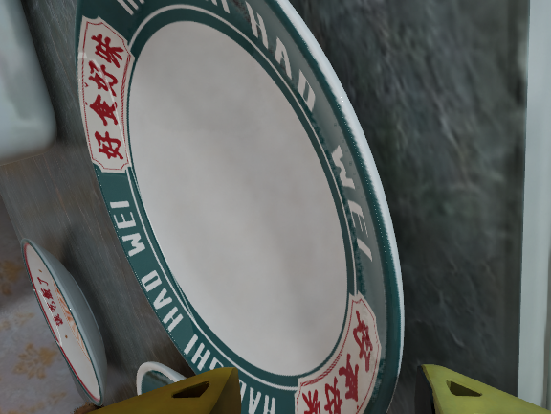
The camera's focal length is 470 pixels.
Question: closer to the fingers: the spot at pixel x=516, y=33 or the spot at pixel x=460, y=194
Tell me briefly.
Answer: Nearer: the spot at pixel x=460, y=194

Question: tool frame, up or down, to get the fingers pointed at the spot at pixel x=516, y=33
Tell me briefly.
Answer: The gripper should go up.

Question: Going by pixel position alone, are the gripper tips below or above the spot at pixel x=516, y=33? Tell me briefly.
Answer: The gripper tips appear below the spot at pixel x=516, y=33 in the camera image.

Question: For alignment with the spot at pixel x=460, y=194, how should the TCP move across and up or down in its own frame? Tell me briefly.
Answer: It's 3.2 cm to the right and 3.5 cm up.

